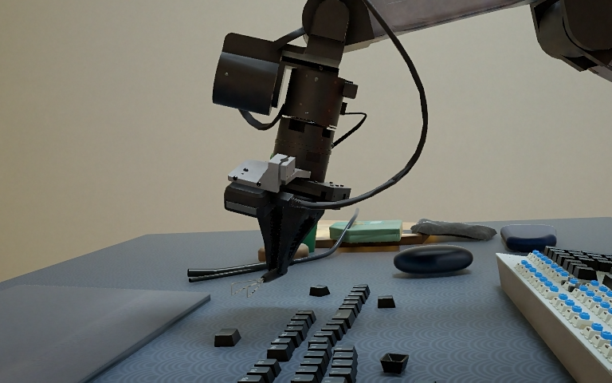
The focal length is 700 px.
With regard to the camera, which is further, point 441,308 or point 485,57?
point 485,57

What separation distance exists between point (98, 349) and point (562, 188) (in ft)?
6.27

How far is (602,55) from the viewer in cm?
67.5

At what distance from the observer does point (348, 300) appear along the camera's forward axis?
0.71 m

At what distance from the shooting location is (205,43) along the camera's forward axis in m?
2.39

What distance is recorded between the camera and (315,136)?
2.240 ft

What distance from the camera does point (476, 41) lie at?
87.64 inches

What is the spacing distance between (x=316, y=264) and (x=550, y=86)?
4.918ft

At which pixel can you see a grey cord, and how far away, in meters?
(331,251), 1.025 meters

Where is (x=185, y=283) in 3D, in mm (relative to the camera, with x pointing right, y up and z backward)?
(-154, -117, -893)

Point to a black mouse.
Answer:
[409,258]

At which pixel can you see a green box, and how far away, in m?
(359, 234), 1.051 m

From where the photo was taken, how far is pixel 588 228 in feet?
3.78

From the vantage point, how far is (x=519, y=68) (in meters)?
2.21

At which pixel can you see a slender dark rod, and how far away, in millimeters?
(194, 273), 910 millimeters

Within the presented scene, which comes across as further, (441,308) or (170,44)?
(170,44)

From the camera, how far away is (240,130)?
2.39 meters

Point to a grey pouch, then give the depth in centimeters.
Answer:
(457, 228), 110.2 centimeters

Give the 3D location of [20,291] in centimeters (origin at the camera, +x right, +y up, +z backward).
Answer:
(-32.7, -11.5, -80.4)

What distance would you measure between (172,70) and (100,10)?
0.34m

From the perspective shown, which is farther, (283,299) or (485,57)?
(485,57)

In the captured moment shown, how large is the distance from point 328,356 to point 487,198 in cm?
180.7
